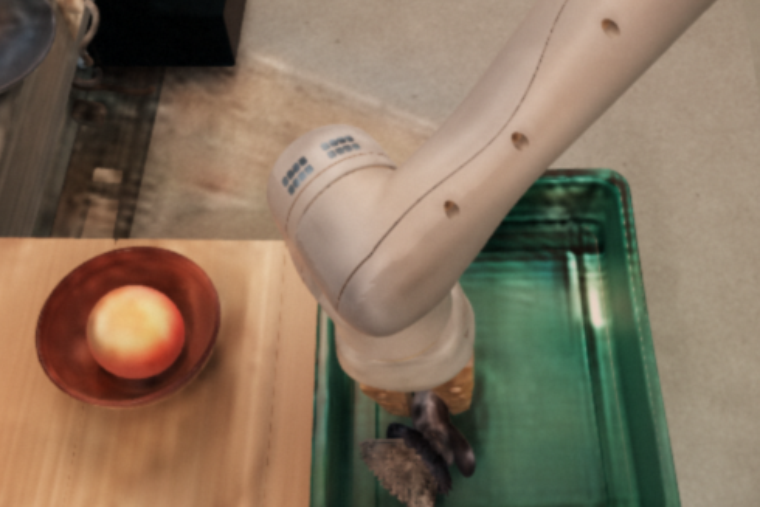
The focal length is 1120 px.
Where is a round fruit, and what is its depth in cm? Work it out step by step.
Location: (155, 340)
Endpoints: (87, 331), (184, 331)
Span in the image = 184 - 87 = 97 px
Physical span ≈ 7.3 cm
Depth = focal length * physical span / span in the image = 1120 * 7.3 / 97 = 84.3 cm
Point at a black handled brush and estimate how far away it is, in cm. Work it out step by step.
Location: (413, 459)
Endpoints: (387, 488), (455, 427)
Span in the image = sqrt((455 - 387)^2 + (488 - 427)^2) = 91 px
Physical span ≈ 6.9 cm
Depth = focal length * physical span / span in the image = 1120 * 6.9 / 91 = 84.9 cm
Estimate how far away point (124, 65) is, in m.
1.673
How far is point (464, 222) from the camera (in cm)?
62.2
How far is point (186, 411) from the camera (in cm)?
92.1
